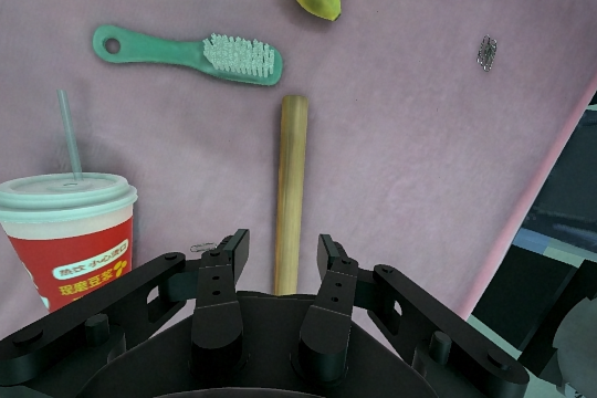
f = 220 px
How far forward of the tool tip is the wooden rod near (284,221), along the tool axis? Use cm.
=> about 7.3 cm
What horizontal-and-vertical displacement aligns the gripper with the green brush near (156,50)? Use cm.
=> 11.9 cm left, 15.6 cm up
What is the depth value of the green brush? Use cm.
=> about 20.5 cm
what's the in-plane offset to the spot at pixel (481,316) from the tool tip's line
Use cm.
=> 32.4 cm right, 20.8 cm down
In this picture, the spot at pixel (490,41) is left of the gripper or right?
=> right
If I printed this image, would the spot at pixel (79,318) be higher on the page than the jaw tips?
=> no
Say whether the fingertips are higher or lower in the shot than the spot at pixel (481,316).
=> higher
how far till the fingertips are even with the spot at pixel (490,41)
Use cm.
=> about 12.1 cm
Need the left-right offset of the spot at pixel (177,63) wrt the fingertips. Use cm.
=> 10.2 cm left
